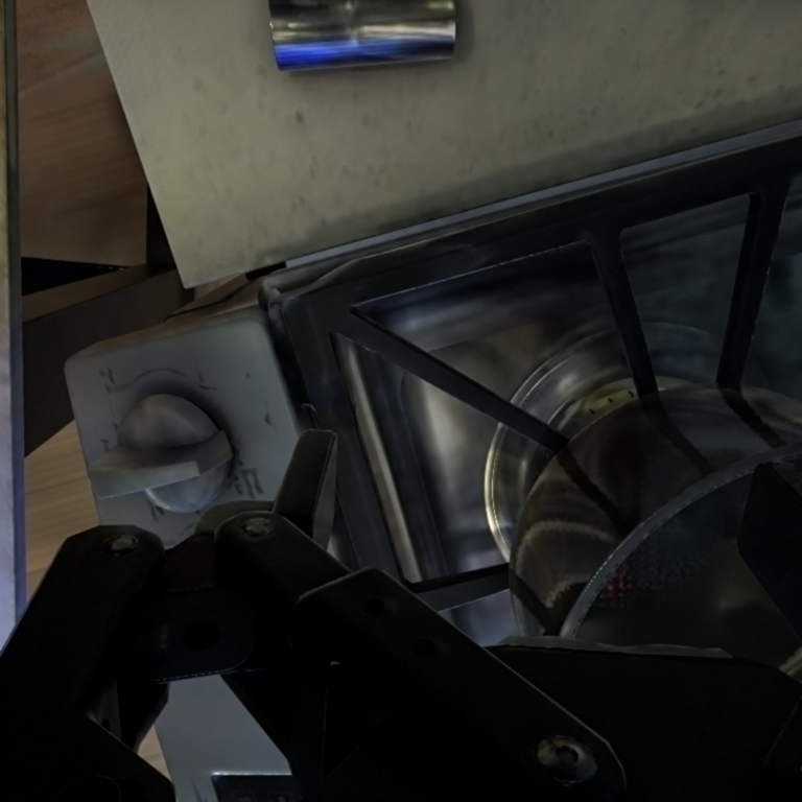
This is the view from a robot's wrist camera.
gripper-frame offset to point 230,464 - Left: 10.7 centimeters; down: 7.2 centimeters; forward: 14.5 centimeters.
gripper-frame offset to point 392,266 - Left: 3.5 centimeters; up: 1.6 centimeters; forward: 14.0 centimeters.
the range knob L-R distance from jaws - Left: 11.9 centimeters.
L/R of point 226,363 w.r.t. gripper - Left.
point 226,363 approach-axis distance ahead of gripper - 14.5 centimeters.
